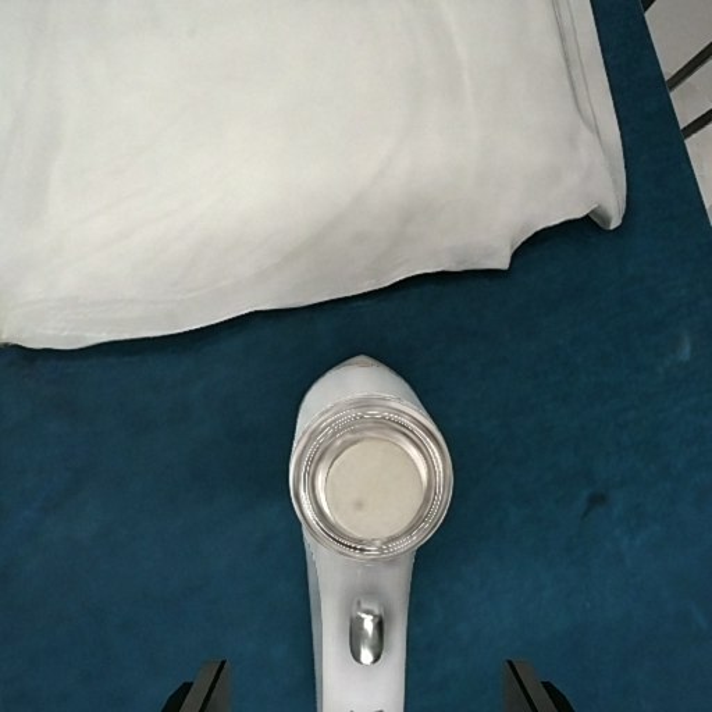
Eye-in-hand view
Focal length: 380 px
**how far left-right is the surface at [123, 419] relative to the hand
Answer in centimetres. Format: JSON Positive means right.**
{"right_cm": -13.8}

**Give me the side offset to the surface at [74, 358], measured from the fingertips. Answer in centimetres. Format: JSON Count right as positive.**
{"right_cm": -16.5}

**Could you tell me how far to the left or right the surface at [708, 346] is from the fingers? Answer in centimetres. Format: JSON Use signs: + is right.**
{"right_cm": 20.9}

**Tell me whether the jaws would still fall short of the surface at [123, 419] once pushed 6 cm along their axis. Format: JSON**
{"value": true}

**In the gripper's frame of reference, is the surface at [123, 419] up or down from the jaws' axis, and how much? Answer in centimetres. Format: JSON Use signs: + is down.**
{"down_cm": -6.9}

**Up or down in my own frame, to aim at the surface at [74, 358]? Format: JSON**
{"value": "up"}

**Along the gripper's forward direction, how far do the fingertips have left to the surface at [708, 346]? Answer in centimetres. Format: JSON**
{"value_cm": 10.3}

**remaining TCP advance to the surface at [74, 358]? Answer in centimetres. Format: JSON**
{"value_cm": 9.3}

